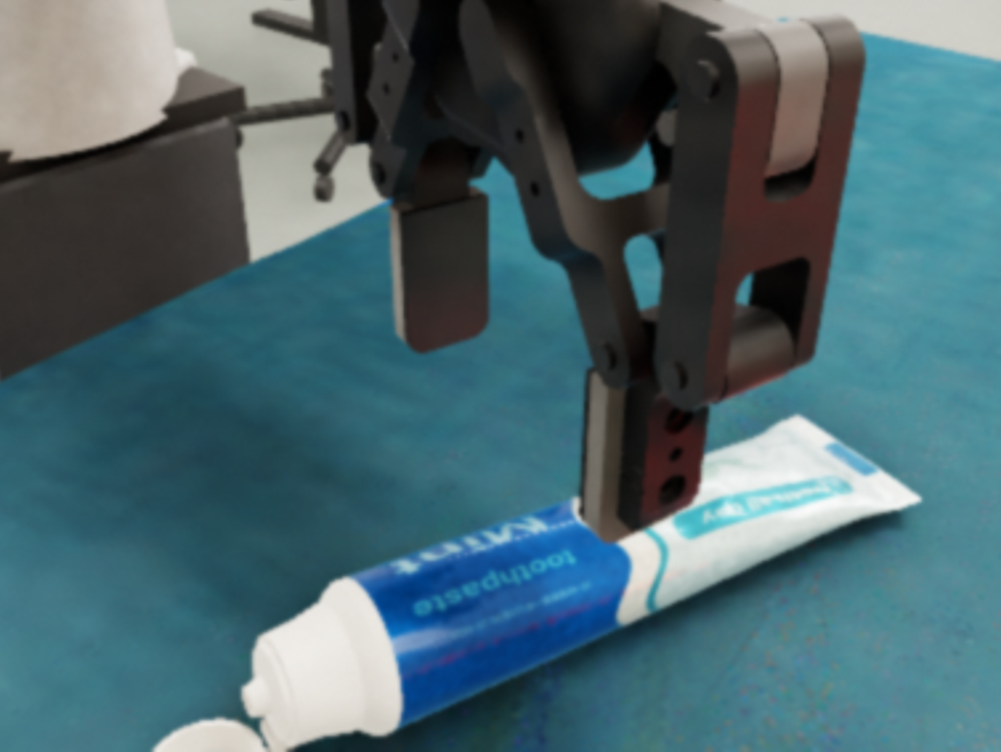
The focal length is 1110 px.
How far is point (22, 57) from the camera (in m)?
0.490
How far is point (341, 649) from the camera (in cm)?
23.3
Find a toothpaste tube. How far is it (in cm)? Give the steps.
Pixel: (519, 615)
Opposite edges: (541, 508), (598, 637)
Size in pixels = √((598 − 541)² + (637 − 508)²) = 141 px
Actual size ≈ 3.4 cm
Distance = focal length × actual size / size in pixels = 1110 × 3.4 / 141 = 26.8 cm
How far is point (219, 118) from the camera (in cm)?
57.9
